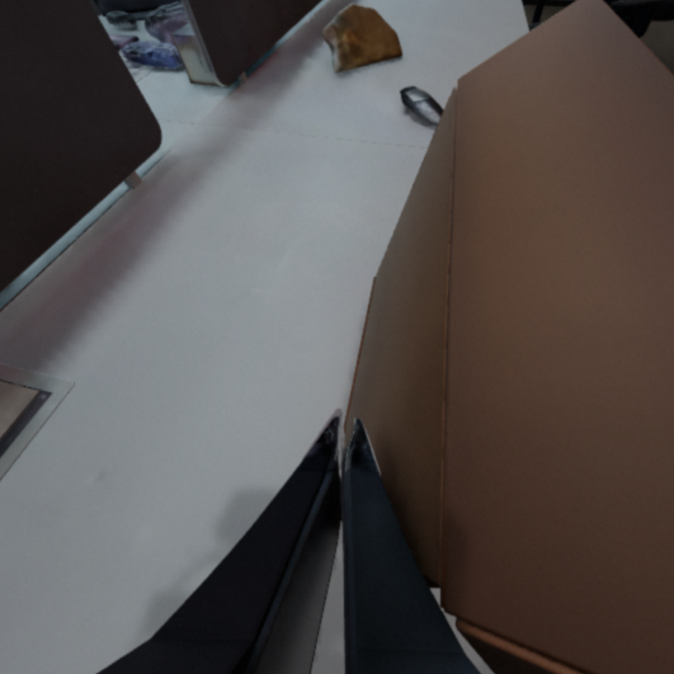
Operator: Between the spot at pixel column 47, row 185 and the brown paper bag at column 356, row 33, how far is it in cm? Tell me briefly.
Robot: About 71.8 cm.
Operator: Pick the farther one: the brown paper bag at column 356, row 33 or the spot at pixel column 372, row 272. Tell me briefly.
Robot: My answer is the brown paper bag at column 356, row 33.
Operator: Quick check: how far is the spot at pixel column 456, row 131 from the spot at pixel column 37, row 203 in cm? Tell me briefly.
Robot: About 51.7 cm.
